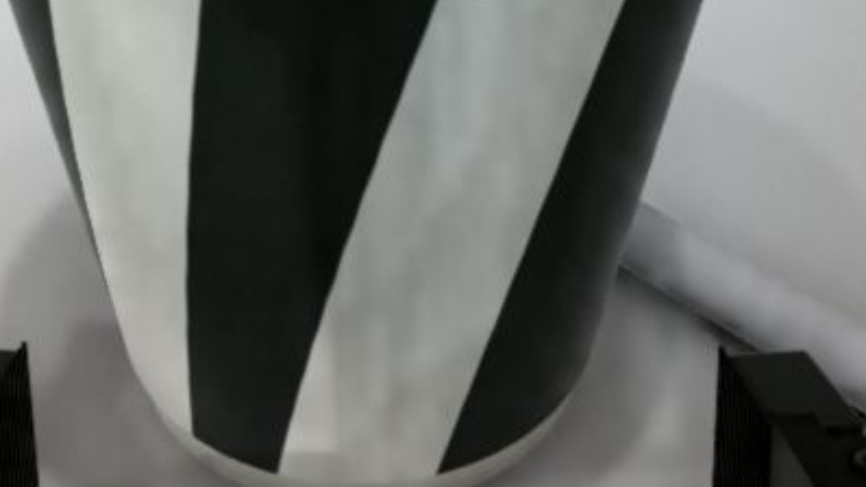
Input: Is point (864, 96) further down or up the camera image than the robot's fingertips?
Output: up
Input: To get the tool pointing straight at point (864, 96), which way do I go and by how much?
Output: right 0.083 m; up 0.012 m
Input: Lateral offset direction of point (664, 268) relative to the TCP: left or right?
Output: right
